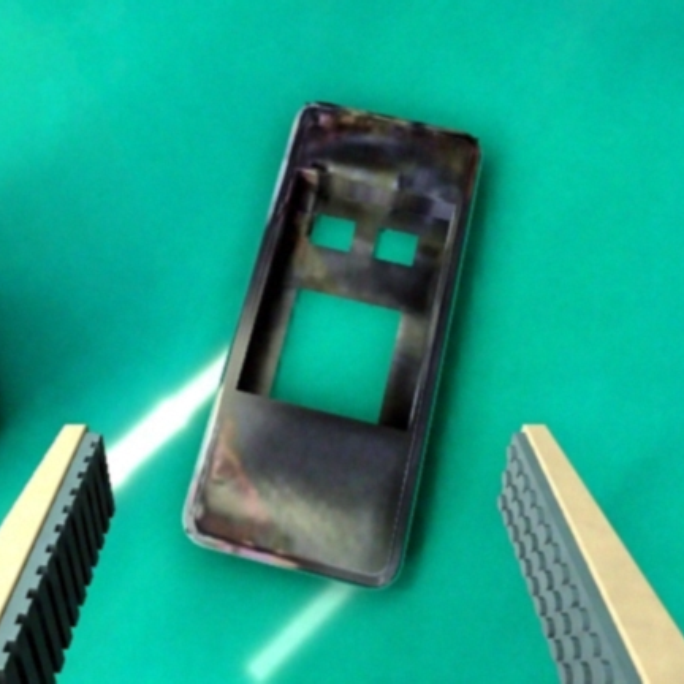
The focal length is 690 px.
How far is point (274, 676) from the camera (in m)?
0.171
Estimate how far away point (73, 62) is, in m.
0.221
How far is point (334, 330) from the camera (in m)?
0.196
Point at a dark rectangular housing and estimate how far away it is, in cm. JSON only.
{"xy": [334, 504], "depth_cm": 17.0}
